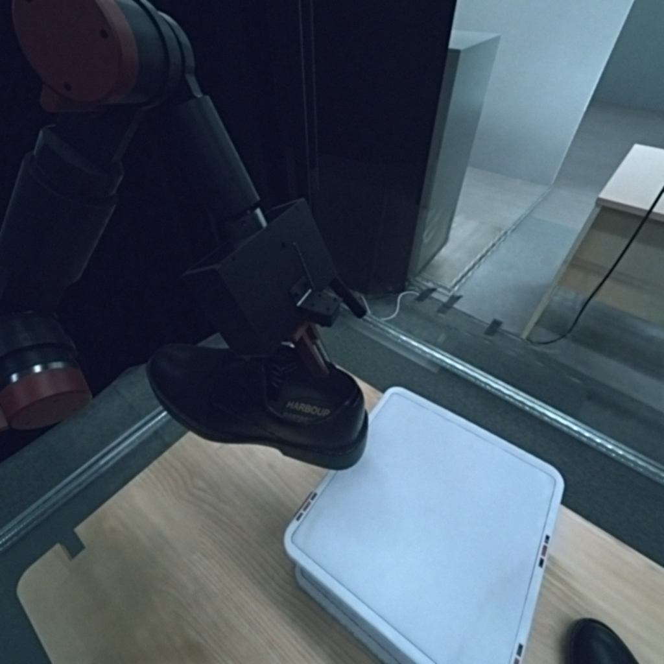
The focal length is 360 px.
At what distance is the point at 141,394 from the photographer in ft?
5.21

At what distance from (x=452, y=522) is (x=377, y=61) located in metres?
1.47

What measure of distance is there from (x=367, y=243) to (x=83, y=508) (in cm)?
160.7

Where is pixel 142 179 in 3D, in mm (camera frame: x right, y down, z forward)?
(-620, -501, 1164)

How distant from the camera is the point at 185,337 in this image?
1.66 metres

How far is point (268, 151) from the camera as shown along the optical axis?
157.5cm

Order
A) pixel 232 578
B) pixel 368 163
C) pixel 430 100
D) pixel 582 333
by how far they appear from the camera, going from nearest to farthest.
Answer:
pixel 232 578 < pixel 430 100 < pixel 368 163 < pixel 582 333

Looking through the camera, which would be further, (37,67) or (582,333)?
(582,333)

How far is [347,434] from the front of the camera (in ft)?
1.15

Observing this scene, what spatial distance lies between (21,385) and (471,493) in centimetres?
46.3

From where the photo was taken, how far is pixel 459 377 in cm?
164.2

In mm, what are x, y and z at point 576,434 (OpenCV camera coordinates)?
(971, 408, 1408)

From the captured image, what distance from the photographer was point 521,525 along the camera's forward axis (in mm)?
389

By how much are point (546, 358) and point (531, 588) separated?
1609mm

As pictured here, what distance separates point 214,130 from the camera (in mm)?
264

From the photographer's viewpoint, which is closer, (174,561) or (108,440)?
(174,561)

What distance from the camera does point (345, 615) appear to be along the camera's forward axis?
46.3 cm

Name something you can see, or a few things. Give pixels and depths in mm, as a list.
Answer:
- black shoe (277, 404): 401 mm
